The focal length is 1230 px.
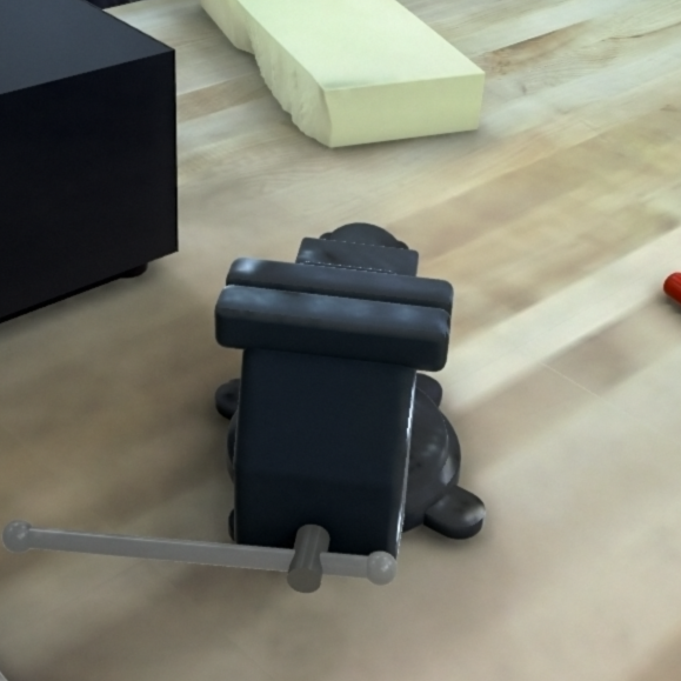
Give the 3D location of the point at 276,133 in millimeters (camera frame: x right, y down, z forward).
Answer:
(-49, -160, 951)

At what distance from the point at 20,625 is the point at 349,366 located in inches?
7.42

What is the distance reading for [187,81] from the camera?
102.0 cm

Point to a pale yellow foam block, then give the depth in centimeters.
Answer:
(264,7), 103.4 centimeters

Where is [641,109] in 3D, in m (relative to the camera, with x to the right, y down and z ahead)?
(0.254, -0.195, 1.033)

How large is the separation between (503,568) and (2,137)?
0.337 metres

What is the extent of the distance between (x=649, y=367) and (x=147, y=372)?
293 mm

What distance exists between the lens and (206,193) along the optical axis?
2.838 feet

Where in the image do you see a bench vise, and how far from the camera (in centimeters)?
[339, 392], 49.1 centimeters

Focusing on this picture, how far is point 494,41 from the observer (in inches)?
44.85

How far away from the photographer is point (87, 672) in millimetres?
519

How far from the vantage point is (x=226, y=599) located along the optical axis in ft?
1.826

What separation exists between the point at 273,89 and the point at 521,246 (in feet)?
0.932

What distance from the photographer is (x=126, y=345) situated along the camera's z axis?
71.1 centimetres

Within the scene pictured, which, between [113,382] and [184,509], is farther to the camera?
[113,382]

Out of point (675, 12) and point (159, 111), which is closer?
point (159, 111)

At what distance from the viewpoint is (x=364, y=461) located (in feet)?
1.622

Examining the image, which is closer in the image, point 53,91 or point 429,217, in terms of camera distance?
point 53,91

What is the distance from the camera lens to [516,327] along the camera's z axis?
75.1cm
